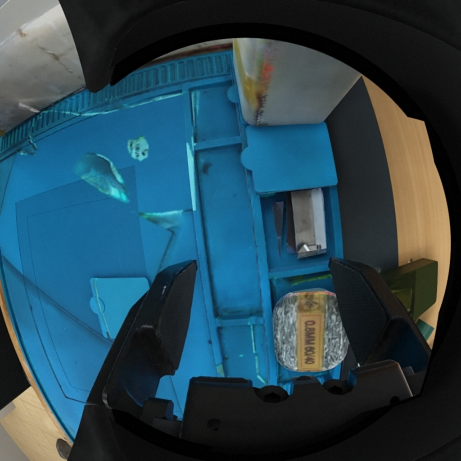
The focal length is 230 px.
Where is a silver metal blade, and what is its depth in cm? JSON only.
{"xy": [310, 208], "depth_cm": 12.9}
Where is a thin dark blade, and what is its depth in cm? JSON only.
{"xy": [279, 215], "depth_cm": 13.2}
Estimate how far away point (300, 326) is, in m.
0.12
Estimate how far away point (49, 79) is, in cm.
10.6
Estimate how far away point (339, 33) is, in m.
0.01
